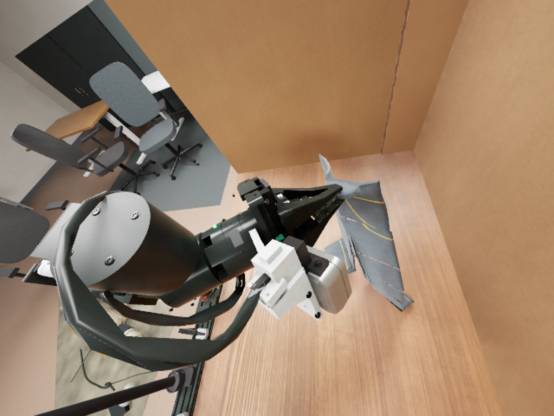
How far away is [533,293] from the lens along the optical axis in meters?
0.298

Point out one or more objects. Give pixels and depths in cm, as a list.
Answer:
- denim trousers (381, 239): 25.6 cm

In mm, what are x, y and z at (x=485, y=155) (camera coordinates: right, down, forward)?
(418, -105, 375)

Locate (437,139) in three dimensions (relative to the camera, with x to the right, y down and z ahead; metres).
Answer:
(0.472, -0.202, 0.549)

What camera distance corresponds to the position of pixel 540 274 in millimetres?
285

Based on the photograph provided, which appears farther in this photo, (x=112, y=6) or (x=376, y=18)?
(x=112, y=6)

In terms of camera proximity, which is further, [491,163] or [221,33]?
[221,33]

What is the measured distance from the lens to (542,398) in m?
0.296

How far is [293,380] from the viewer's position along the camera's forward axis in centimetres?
50.8

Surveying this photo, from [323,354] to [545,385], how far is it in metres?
0.388

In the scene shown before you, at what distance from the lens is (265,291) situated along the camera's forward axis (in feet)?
0.330

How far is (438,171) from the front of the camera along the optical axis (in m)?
0.558

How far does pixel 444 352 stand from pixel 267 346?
0.451 metres

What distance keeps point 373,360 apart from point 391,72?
2.522 ft

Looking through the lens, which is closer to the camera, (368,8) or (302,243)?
(302,243)

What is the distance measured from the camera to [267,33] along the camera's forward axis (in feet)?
1.563

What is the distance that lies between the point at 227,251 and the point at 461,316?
0.626 metres

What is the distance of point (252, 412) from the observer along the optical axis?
0.503m
